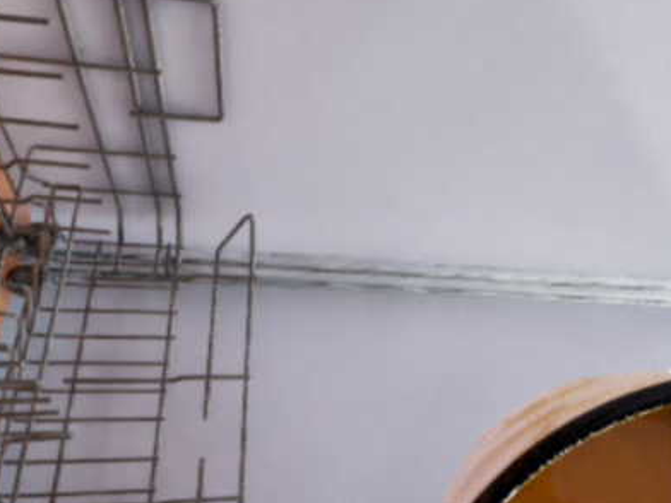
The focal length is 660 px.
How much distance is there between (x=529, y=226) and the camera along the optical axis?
796mm

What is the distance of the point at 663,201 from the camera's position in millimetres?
747

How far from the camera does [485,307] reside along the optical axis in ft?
2.841

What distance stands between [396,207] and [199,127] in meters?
0.231

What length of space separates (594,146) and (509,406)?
0.332m

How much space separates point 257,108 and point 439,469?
438 mm

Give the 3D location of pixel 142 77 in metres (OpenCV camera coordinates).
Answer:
(-0.163, -0.150, 0.622)

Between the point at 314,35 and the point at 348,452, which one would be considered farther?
the point at 348,452

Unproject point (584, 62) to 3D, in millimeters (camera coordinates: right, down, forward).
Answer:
(225, -171, 583)

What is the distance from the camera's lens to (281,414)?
0.764 metres

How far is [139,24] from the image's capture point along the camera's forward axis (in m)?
0.576

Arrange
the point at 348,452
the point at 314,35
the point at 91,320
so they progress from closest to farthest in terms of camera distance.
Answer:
the point at 314,35
the point at 348,452
the point at 91,320

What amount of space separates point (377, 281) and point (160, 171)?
282 millimetres

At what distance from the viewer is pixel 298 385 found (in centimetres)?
78.4

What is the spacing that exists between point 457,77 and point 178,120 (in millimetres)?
265

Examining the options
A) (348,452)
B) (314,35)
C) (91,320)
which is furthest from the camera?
(91,320)

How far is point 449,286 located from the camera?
2.785 feet

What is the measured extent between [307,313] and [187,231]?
0.170 metres

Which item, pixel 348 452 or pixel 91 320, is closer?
pixel 348 452

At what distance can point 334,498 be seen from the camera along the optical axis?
71.8 centimetres

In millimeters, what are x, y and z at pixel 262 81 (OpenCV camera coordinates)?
(-61, -150, 619)

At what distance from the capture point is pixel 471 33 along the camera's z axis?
1.849 ft
